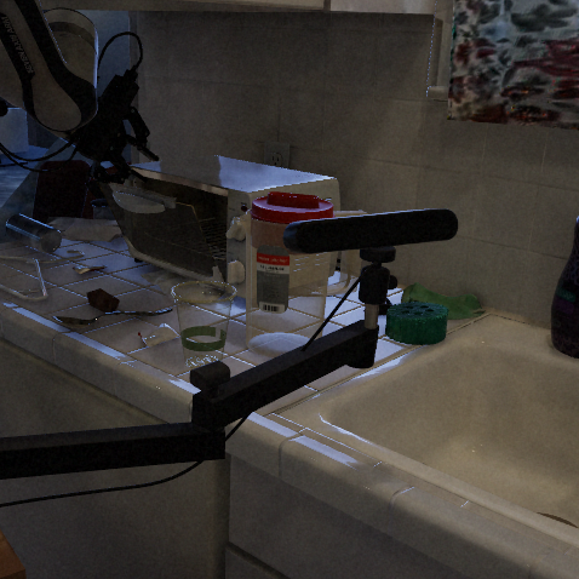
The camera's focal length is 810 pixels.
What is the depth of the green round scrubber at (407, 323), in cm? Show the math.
Actual span ≈ 9.2 cm
Edges: (386, 323), (446, 323)
Span in pixels = 446 - 386 = 60 px
Distance from the camera = focal length * actual span / span in pixels = 810 * 9.2 / 60 = 124.2 cm
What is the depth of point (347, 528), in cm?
93.7
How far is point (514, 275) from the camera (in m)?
1.361
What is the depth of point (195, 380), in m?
0.614
